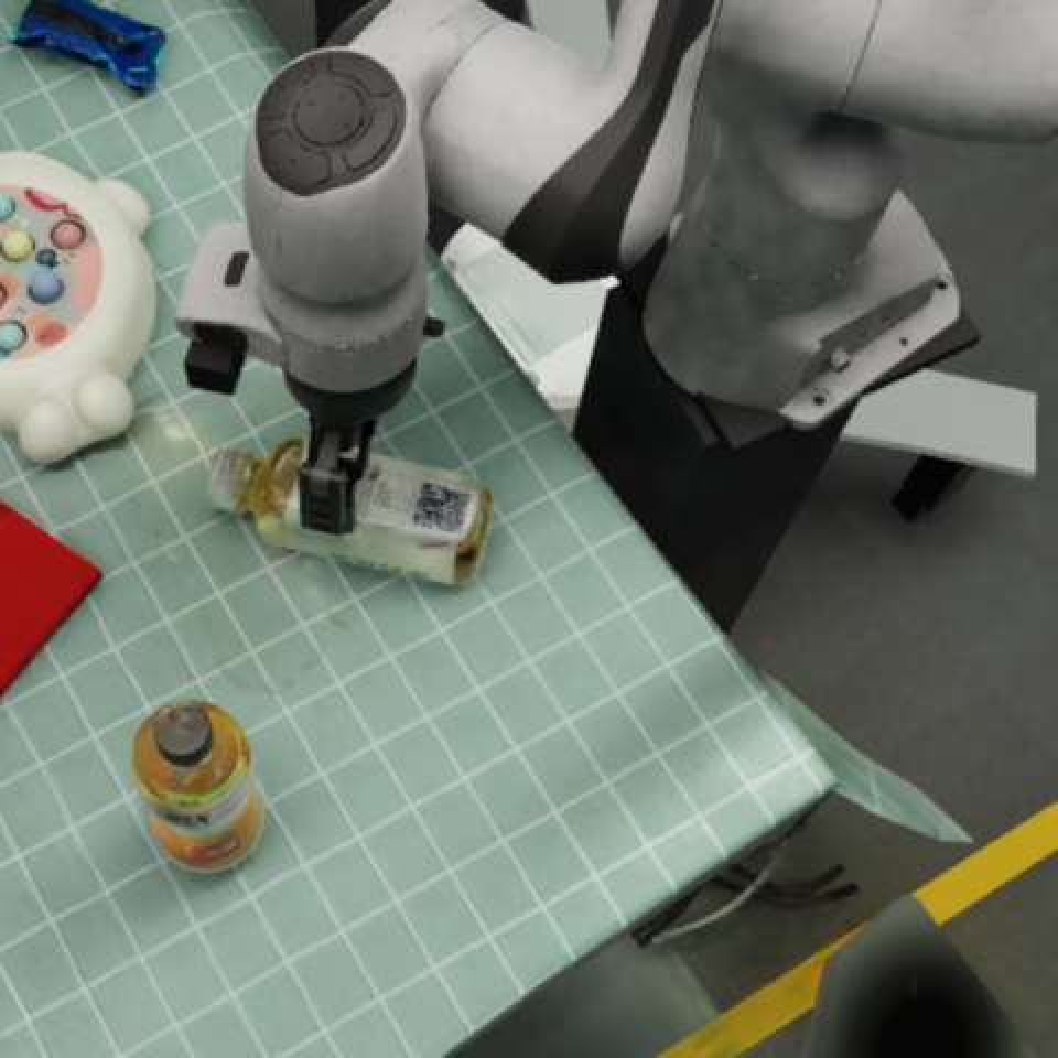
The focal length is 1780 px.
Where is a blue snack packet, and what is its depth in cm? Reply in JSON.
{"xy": [113, 38], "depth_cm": 134.6}
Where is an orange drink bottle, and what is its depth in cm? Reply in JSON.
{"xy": [203, 836], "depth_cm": 103.6}
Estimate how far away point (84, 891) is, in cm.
110.9
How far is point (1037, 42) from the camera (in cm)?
89.8
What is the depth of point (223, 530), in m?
1.207
